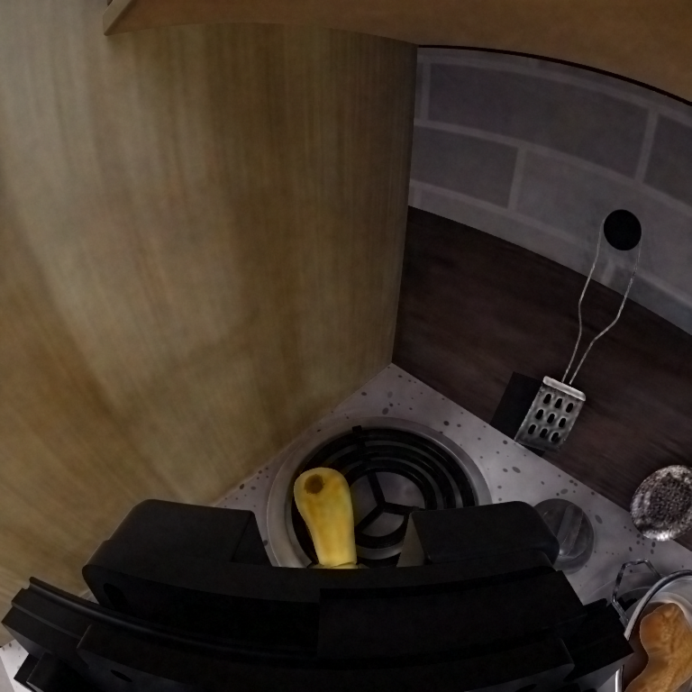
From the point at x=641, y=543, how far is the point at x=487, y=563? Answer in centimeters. 24.8 centimetres
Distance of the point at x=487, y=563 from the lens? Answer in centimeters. 3.4 centimetres
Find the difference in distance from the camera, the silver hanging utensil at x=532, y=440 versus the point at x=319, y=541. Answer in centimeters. 4.6 centimetres
